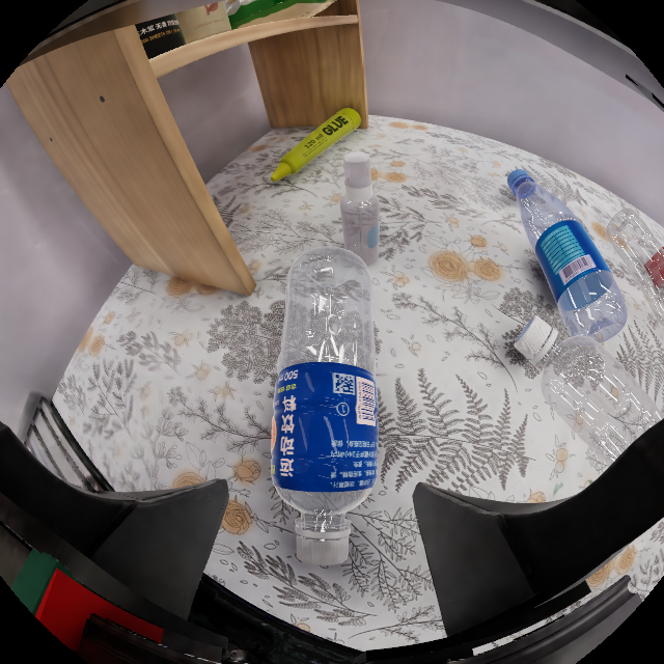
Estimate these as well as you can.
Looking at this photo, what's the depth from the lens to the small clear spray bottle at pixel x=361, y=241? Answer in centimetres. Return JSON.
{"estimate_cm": 23.0}
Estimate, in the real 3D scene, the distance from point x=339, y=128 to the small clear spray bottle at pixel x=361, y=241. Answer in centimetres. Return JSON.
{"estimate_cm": 27.4}
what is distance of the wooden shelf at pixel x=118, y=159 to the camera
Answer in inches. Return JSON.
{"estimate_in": 5.3}
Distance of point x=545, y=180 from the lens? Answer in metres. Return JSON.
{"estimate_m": 0.315}
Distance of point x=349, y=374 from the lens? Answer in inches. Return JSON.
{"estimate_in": 5.9}
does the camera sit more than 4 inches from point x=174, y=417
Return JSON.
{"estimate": true}
